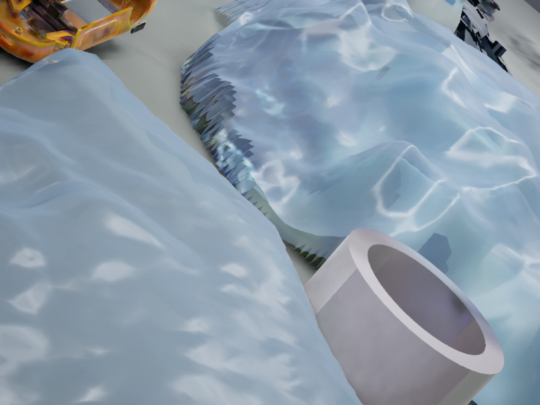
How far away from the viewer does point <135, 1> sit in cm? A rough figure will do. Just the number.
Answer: 66
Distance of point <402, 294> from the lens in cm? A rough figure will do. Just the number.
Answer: 58
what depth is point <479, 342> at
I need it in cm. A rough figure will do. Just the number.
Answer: 55
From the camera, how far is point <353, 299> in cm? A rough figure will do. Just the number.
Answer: 50
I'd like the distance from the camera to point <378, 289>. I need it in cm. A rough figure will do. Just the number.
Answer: 50
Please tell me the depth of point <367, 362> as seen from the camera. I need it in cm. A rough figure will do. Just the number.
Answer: 50
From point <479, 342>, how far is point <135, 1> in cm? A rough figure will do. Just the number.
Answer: 29
